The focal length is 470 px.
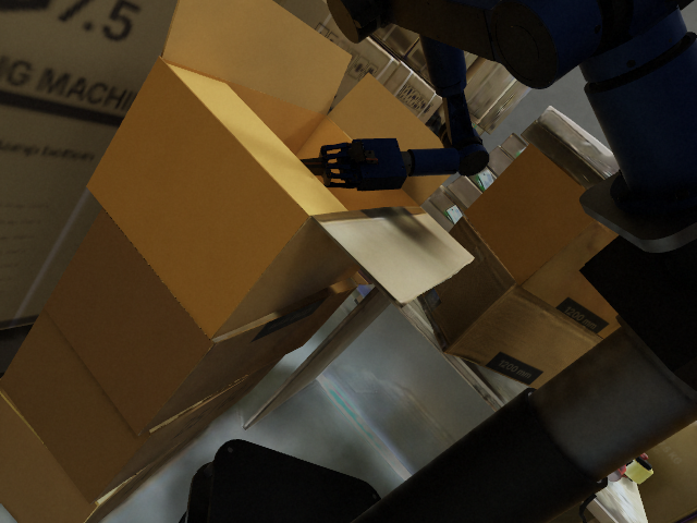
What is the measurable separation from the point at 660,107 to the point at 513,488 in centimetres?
50.4

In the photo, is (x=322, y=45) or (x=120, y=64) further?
(x=322, y=45)

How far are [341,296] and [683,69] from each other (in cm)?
84.7

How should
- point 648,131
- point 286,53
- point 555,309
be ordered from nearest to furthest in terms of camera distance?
point 648,131 → point 286,53 → point 555,309

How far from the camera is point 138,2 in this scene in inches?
28.99

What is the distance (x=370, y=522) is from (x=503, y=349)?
65.2 cm

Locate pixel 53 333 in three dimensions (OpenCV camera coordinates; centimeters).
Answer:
(-53.6, 13.2, 86.0)

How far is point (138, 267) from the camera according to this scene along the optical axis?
740mm

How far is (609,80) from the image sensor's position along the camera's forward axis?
43.1 centimetres

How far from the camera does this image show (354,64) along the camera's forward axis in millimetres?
1316

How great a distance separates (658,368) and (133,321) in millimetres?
744

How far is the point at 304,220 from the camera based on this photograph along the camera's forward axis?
2.015ft

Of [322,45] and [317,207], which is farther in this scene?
[322,45]

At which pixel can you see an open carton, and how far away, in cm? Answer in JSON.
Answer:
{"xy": [249, 236], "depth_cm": 65.1}

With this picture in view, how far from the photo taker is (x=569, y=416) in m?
0.623

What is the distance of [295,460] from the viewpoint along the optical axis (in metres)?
1.129

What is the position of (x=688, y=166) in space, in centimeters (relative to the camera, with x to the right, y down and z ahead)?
(30.9, -8.7, 42.9)

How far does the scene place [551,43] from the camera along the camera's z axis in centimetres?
37.6
